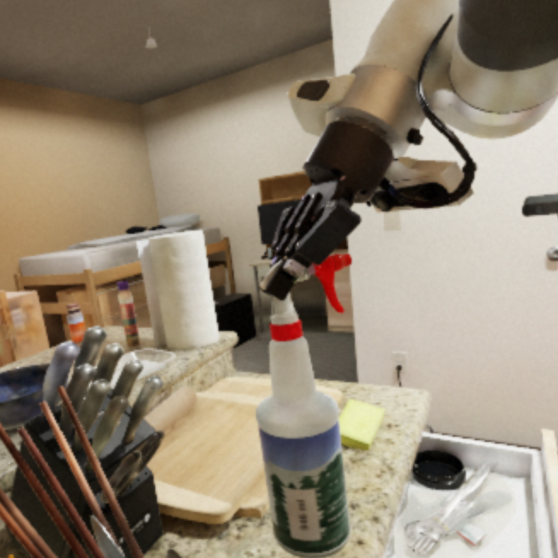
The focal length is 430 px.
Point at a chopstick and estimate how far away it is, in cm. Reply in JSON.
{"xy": [98, 552], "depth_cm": 32.1}
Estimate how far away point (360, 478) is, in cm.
67.1
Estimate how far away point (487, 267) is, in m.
1.808
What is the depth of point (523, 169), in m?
1.665
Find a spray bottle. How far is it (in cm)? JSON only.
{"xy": [301, 442], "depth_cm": 41.9}
